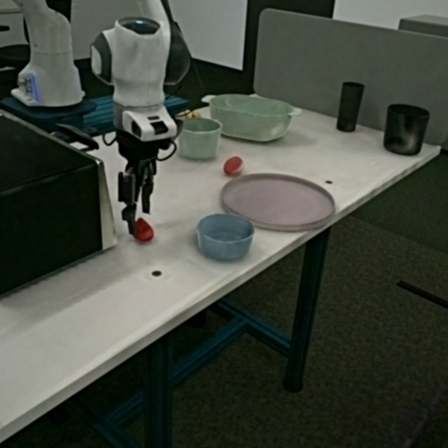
Width-wise, the blue bowl at pixel 221,237 comes in at 4.1 inches.
Looking at the blue bowl at pixel 221,237 and the green colander basket, the camera sits closer to the blue bowl.
Of the toaster oven and the purple round plate at pixel 288,198, the camera is farther from the purple round plate.
